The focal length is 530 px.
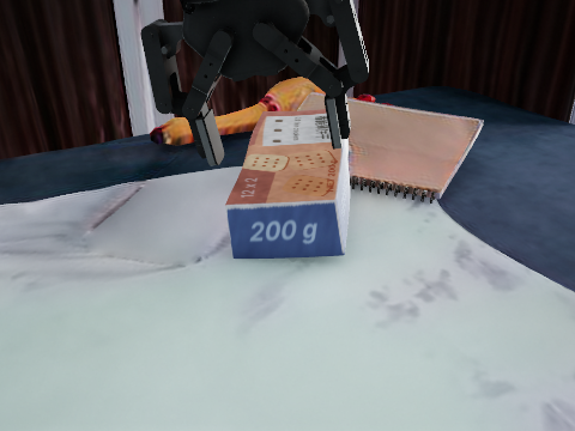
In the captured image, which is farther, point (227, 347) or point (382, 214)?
point (382, 214)

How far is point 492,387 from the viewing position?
0.289 m

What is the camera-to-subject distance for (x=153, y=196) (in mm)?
501

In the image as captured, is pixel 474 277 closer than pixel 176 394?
No

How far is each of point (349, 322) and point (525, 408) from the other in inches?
4.35

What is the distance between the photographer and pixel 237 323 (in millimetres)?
338

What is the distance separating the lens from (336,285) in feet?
1.225

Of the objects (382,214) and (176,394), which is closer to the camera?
(176,394)

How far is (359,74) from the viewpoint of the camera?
1.103 ft

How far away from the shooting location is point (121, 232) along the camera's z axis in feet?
1.447

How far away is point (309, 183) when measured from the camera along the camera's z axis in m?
0.401

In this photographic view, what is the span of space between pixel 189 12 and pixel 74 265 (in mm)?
204

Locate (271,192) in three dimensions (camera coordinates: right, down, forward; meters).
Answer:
(-0.012, -0.018, 0.396)

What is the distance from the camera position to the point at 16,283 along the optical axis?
37.9cm

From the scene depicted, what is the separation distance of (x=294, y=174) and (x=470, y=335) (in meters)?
0.178

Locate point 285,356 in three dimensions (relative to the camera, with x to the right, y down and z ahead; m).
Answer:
(-0.001, 0.083, 0.312)

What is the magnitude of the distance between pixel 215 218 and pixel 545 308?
10.53 inches
